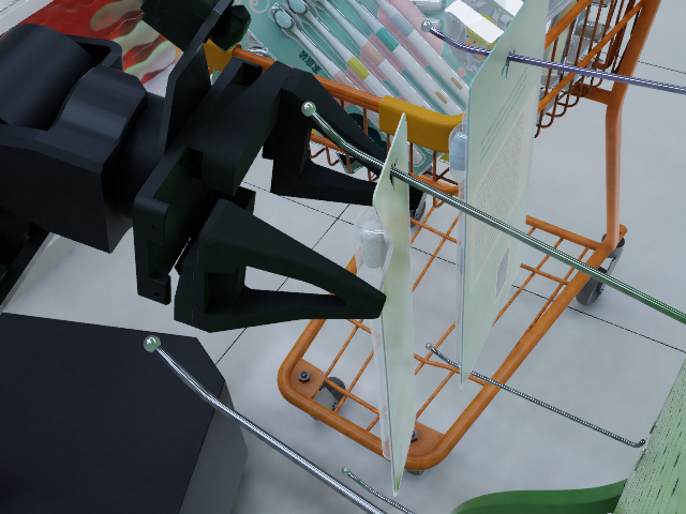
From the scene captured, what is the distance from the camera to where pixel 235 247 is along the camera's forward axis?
28.6 cm

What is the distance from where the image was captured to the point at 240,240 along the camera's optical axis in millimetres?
287

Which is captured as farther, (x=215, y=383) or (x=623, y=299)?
(x=623, y=299)

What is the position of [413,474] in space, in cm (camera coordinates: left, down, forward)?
(-10.7, 33.1, 116.9)

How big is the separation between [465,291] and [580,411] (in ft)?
2.972

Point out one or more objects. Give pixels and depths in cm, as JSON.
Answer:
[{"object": "metal hook", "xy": [645, 298], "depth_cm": 27.2}, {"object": "pale toothbrush card pack", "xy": [387, 217], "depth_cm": 31.1}]

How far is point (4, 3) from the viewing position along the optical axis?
1325 mm

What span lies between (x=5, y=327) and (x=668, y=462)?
1032 millimetres

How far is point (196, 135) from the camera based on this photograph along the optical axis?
1.021 feet

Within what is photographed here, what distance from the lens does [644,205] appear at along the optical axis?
1.553 meters

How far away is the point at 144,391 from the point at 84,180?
0.776 m

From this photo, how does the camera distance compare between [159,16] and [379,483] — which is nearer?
[159,16]

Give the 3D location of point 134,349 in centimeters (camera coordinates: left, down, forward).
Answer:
(29.3, 13.0, 108.2)

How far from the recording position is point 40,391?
3.430 ft

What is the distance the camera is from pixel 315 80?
13.70 inches

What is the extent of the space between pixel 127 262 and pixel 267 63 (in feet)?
3.102

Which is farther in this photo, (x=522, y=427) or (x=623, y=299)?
(x=623, y=299)

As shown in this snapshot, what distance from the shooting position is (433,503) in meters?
1.163
